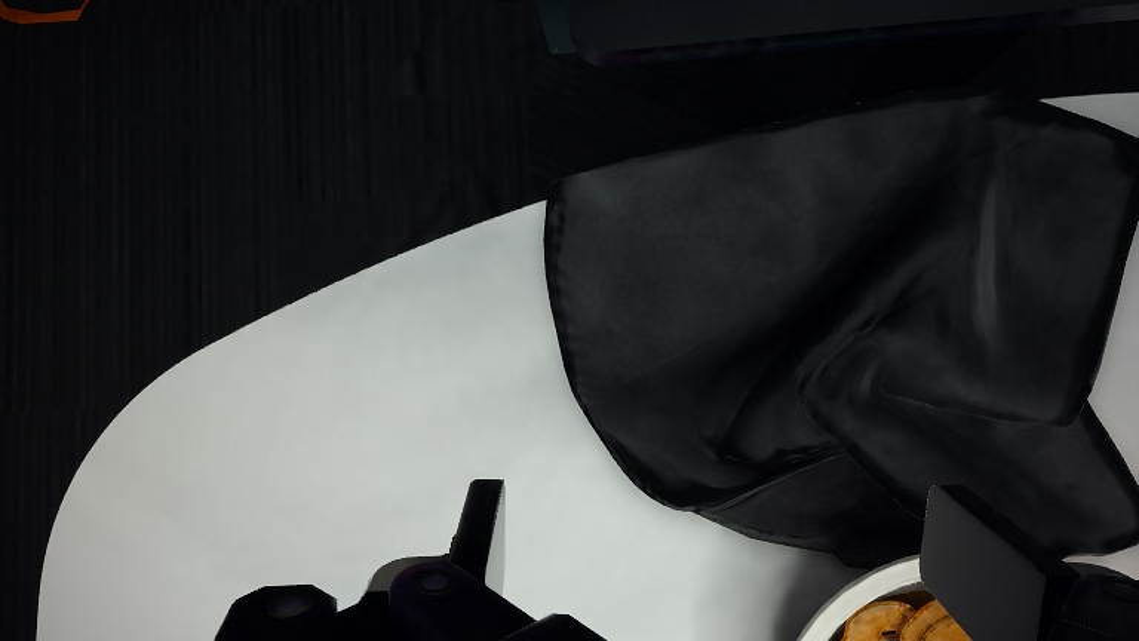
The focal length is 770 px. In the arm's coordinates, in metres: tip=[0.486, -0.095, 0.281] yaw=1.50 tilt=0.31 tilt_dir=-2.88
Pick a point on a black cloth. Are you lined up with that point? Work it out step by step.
Black cloth: at (816, 362)
Spot straight below the gripper: (663, 433)
Error right in the image ≈ 0.072 m
Error up in the image ≈ 0.035 m
Image right, in the arm's axes = (cos(yaw), sin(yaw)) = (cos(1.50), sin(1.50)) = (0.071, 0.997)
Image up, in the arm's axes = (-sin(yaw), cos(yaw)) = (-0.997, 0.071)
Move = error right * image right + error up * image up = 0.072 * (0.071, 0.997) + 0.035 * (-0.997, 0.071) = (-0.030, 0.074) m
Goal = tip + move = (0.486, -0.095) + (-0.030, 0.074) = (0.456, -0.021) m
Length of the move = sqrt((-0.030)^2 + 0.074^2) = 0.080 m
Lined up (within 0.02 m)? 0.080 >= 0.02, so no
